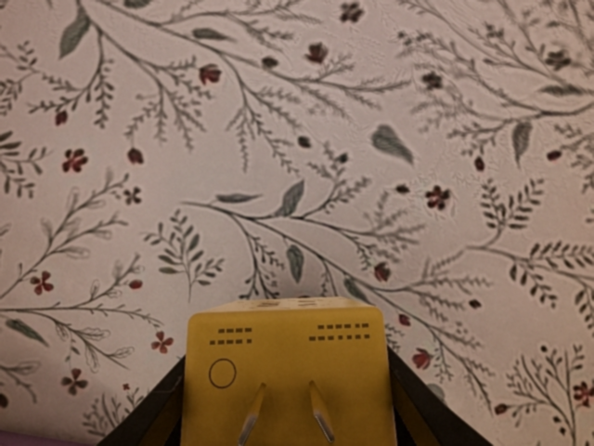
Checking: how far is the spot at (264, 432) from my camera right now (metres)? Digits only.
0.068
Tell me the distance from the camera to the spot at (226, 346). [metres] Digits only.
0.073
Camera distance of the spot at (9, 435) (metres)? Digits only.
0.143
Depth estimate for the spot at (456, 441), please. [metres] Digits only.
0.051
